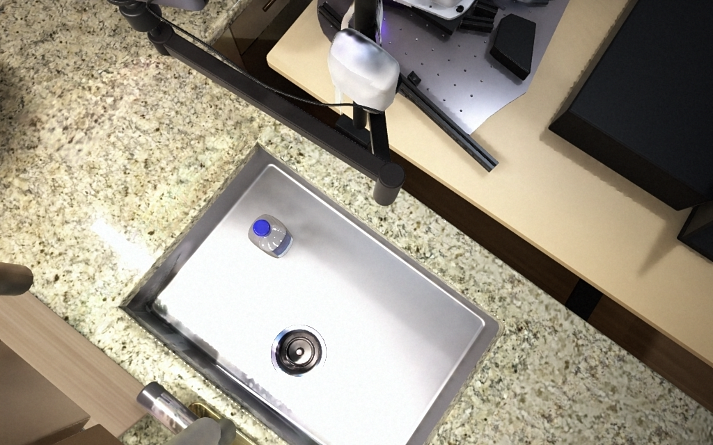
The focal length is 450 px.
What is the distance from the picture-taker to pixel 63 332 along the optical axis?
2.394 feet

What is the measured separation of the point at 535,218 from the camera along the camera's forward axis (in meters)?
0.865

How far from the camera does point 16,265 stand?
161 mm

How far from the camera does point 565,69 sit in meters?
0.931

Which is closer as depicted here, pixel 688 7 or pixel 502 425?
pixel 502 425

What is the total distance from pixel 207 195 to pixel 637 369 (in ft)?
2.675

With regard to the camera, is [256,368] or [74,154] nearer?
[74,154]

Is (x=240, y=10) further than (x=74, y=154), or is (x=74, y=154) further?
(x=240, y=10)

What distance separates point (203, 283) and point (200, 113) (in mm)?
351

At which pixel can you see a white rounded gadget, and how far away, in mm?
[378,81], 503 mm

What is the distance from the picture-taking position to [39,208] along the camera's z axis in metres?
0.792

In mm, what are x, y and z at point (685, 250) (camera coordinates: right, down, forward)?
(634, 54, 861)

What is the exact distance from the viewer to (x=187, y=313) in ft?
3.053

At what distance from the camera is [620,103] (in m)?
0.825

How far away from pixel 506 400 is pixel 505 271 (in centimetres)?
21.9

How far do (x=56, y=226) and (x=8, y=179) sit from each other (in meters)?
0.128

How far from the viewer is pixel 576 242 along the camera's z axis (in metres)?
0.858

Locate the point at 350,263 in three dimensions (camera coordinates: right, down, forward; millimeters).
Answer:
(-13, 88, 963)

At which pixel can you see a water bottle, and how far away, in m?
(279, 232), 0.830 m
